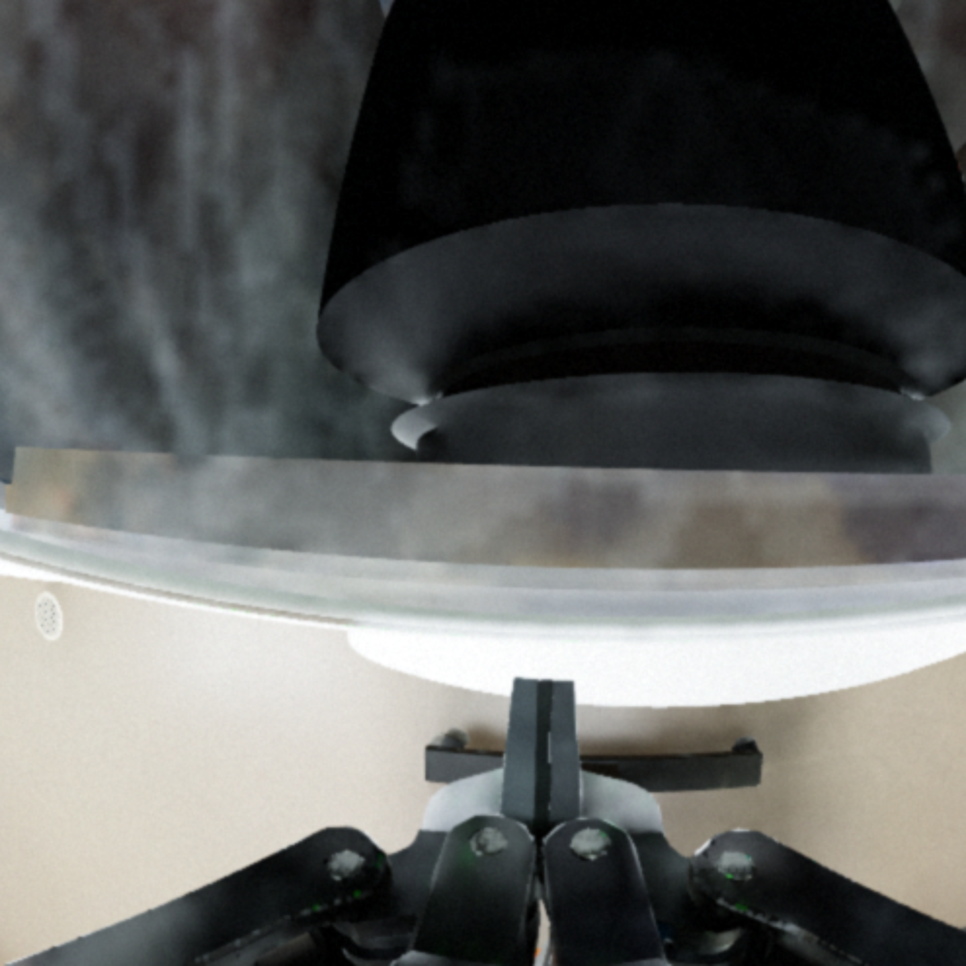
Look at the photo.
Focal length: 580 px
In the tool frame, the spot at [615, 94] is offset from the fingertips by 2.8 cm to the right, 19.7 cm up and 19.1 cm forward.
To grasp the spot at [520, 200], the jaws have to slide left.
The spot at [561, 369] lies roughly 22.7 cm from the fingertips.
The gripper's remaining advance to be level with the spot at [520, 200] is 18.2 cm.
